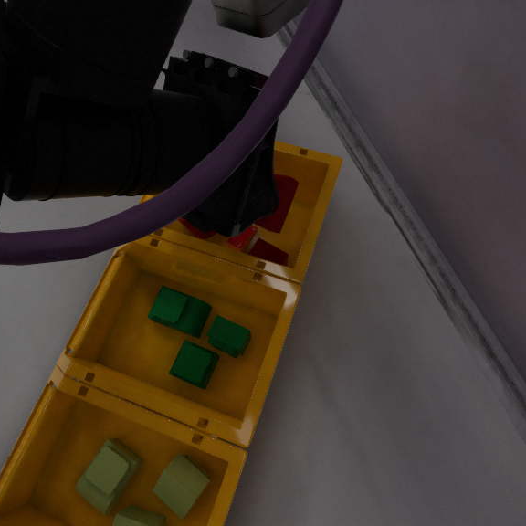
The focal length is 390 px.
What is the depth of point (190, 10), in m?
0.52
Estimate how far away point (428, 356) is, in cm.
35.0
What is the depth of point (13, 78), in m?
0.14
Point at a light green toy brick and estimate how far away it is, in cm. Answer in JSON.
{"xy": [103, 484], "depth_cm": 30.4}
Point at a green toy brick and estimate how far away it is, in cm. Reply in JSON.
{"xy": [200, 366], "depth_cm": 33.1}
